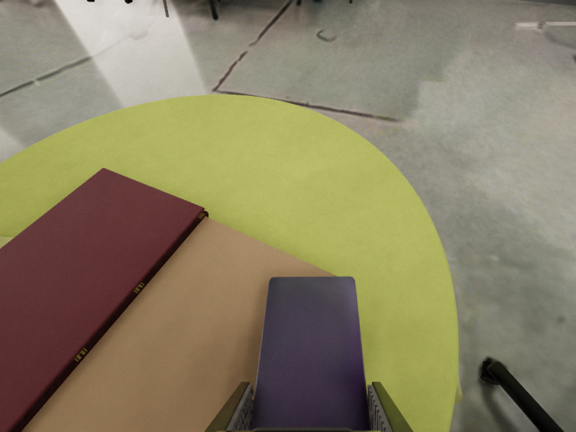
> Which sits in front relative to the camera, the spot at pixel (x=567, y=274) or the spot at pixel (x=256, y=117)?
The spot at pixel (x=256, y=117)
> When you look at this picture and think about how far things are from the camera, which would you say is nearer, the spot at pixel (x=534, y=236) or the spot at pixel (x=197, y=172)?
The spot at pixel (x=197, y=172)
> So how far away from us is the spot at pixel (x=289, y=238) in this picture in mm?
301 millimetres
